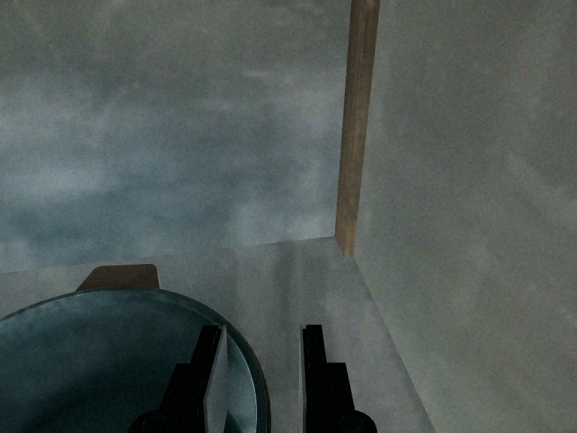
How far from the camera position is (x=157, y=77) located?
0.775 feet

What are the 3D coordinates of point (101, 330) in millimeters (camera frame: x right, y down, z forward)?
(-81, 49, 197)

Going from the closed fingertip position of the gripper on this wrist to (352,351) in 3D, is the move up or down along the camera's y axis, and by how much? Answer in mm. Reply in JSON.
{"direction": "down", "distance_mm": 20}

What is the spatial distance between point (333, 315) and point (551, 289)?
0.486 feet

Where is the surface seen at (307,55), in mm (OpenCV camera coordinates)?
(10, -86, 244)

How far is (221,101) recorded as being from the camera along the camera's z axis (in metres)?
0.249

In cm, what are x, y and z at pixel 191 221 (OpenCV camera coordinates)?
(-6.1, 0.3, 28.9)

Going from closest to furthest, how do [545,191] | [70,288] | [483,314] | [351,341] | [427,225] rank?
[545,191] → [483,314] → [427,225] → [351,341] → [70,288]

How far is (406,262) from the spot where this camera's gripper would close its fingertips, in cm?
8.9

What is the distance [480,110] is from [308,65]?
0.125 meters

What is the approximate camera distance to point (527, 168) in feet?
0.406

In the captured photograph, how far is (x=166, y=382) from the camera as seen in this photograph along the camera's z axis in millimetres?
213

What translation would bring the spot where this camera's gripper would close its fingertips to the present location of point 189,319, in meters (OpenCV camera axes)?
(-0.032, -0.007, 0.032)

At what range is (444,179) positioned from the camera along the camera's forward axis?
0.556 ft

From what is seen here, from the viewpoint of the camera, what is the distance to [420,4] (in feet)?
0.571

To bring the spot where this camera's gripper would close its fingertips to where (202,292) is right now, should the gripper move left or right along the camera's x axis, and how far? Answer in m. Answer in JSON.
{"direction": "left", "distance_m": 0.043}

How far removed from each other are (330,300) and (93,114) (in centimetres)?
16.6

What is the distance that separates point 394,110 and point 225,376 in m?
0.136

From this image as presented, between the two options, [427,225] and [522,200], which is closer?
[522,200]

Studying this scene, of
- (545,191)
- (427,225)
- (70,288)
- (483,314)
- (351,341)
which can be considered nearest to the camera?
(545,191)

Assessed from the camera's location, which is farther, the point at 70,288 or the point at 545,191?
the point at 70,288

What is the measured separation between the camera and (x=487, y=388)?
155 mm

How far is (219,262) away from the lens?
0.293 metres

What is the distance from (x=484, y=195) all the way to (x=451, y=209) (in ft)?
0.071

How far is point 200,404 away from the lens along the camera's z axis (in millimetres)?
116

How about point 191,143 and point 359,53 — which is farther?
point 191,143

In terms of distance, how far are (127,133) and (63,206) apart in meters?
0.061
